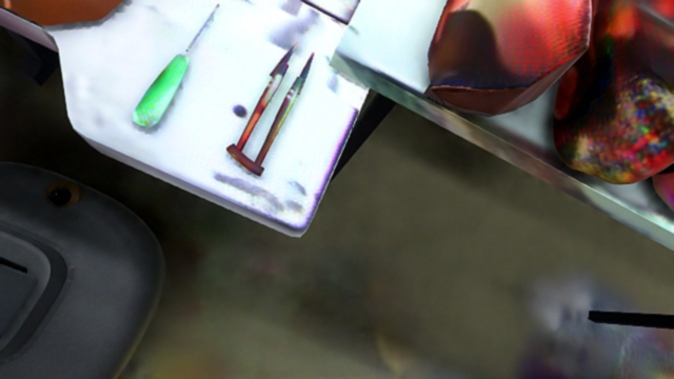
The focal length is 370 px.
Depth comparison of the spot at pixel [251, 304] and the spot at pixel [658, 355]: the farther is the spot at pixel [658, 355].
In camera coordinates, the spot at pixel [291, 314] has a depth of 1.132 metres.
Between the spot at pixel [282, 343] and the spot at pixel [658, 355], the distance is 1.434 metres.
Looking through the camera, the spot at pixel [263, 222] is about 0.330 metres away.
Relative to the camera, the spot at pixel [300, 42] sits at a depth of 0.361 metres.
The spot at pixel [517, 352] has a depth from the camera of 1.283 metres.
